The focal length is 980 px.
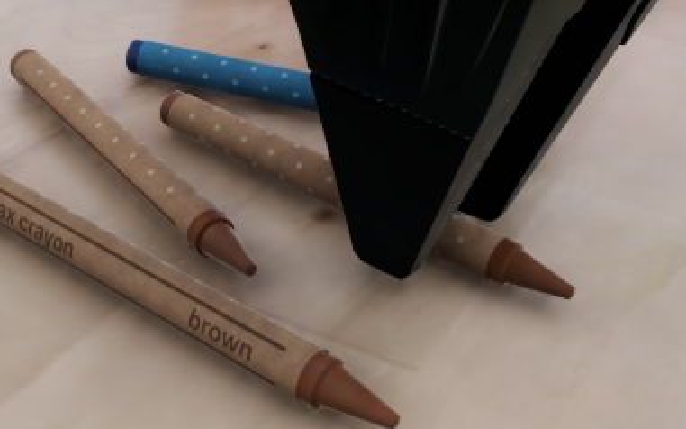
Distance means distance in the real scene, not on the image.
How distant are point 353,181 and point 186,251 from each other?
33 mm

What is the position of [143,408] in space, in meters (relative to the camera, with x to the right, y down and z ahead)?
(-0.027, 0.026, 0.130)

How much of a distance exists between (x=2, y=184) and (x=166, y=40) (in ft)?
0.31

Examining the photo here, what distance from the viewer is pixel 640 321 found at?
160 millimetres

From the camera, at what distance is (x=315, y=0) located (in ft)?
0.44

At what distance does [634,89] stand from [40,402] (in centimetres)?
17.2

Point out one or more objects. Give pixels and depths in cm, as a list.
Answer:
- brown crayon (274, 363): 13.1 cm
- blue crayon (143, 58): 21.9 cm

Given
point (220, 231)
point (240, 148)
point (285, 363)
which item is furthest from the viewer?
point (240, 148)

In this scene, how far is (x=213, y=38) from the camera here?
25.0cm

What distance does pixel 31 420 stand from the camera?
126 mm

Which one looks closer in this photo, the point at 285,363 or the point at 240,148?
the point at 285,363

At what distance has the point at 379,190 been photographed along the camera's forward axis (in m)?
0.15

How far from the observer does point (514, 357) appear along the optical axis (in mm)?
148

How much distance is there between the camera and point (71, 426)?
0.13m

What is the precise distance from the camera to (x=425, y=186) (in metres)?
0.14

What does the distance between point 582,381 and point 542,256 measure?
0.03 meters

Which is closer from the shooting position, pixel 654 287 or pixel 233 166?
pixel 654 287

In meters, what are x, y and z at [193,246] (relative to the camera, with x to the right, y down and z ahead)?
(-0.025, 0.005, 0.160)
